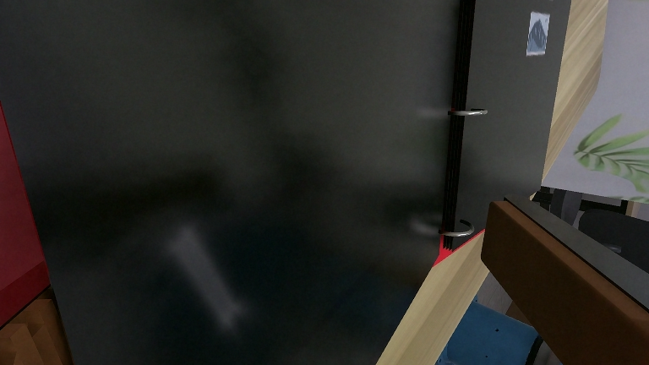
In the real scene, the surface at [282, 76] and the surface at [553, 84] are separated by 15 inches, point to point.
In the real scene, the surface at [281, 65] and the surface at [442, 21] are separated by 5 inches, point to point.
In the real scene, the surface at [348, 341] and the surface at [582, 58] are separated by 22 inches, point to point.
